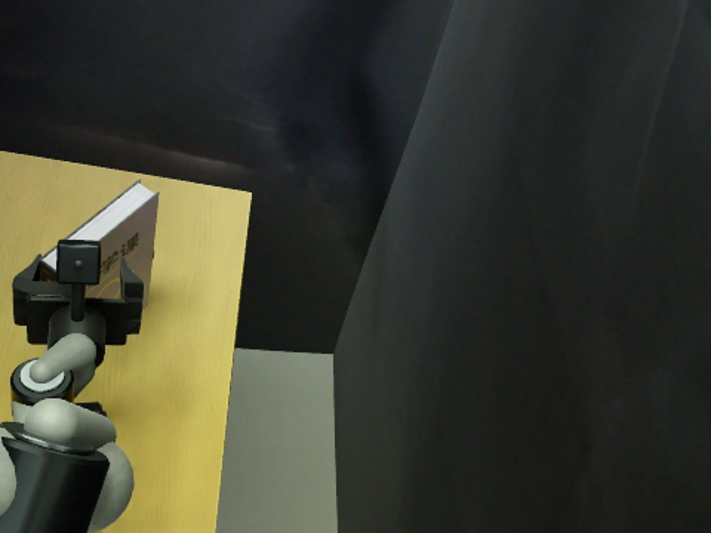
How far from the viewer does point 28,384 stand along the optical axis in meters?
0.92

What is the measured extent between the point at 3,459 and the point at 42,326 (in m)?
0.44

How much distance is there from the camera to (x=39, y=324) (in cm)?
102.4

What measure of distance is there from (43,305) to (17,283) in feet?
0.12

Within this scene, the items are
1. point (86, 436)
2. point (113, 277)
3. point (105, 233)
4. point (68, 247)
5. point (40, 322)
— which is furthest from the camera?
point (113, 277)

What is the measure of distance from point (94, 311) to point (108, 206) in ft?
0.51

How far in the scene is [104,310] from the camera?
1.02 meters

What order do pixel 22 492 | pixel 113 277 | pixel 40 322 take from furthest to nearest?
pixel 113 277, pixel 40 322, pixel 22 492

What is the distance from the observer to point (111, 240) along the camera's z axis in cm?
111.2

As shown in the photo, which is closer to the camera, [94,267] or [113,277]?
[94,267]

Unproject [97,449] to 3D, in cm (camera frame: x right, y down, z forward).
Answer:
(-18.4, 13.0, 69.8)

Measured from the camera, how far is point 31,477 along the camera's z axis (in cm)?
60.4

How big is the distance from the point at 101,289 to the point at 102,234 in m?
0.10

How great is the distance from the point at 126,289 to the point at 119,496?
0.39 meters

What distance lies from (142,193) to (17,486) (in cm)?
58.6

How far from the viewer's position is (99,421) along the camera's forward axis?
0.69 metres

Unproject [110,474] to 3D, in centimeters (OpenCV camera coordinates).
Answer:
(-17.3, 14.7, 69.2)

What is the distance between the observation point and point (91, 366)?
994mm

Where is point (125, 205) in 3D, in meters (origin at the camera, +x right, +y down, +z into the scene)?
(-0.265, -0.071, 1.128)

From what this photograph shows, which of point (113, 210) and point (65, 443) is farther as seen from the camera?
point (113, 210)

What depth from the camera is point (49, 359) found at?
93.5cm

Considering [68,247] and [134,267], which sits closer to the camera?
[68,247]

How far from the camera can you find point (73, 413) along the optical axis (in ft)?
2.12
